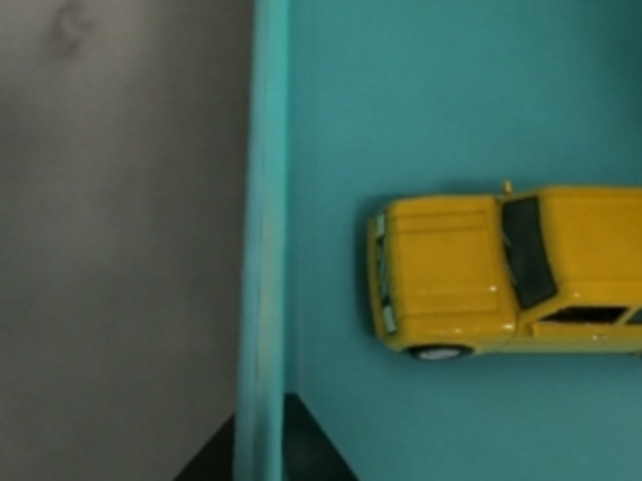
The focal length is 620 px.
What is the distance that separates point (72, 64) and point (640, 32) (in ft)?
0.752

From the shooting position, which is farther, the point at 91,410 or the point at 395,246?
the point at 91,410

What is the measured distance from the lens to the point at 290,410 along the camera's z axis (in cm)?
8.3

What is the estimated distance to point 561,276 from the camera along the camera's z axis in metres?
0.154

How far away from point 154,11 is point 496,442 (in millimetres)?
219

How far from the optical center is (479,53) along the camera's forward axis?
23.0cm

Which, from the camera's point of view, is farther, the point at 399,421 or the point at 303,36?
the point at 303,36

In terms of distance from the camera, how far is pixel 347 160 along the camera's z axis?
0.669 feet

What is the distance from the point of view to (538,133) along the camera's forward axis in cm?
21.9

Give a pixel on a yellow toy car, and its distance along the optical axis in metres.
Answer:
(487, 257), 0.167 metres

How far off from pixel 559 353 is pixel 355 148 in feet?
0.292

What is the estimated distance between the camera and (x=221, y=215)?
0.233m

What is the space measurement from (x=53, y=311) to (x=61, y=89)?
9.4cm

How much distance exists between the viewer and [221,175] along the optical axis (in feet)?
0.788

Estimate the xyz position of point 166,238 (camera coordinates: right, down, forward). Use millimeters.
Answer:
(-58, -1, 227)

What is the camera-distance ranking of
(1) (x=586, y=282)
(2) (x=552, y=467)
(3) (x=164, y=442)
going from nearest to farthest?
(1) (x=586, y=282)
(2) (x=552, y=467)
(3) (x=164, y=442)

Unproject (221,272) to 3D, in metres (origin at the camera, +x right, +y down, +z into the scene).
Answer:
(-0.037, 0.011, 0.225)

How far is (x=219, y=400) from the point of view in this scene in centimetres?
20.7
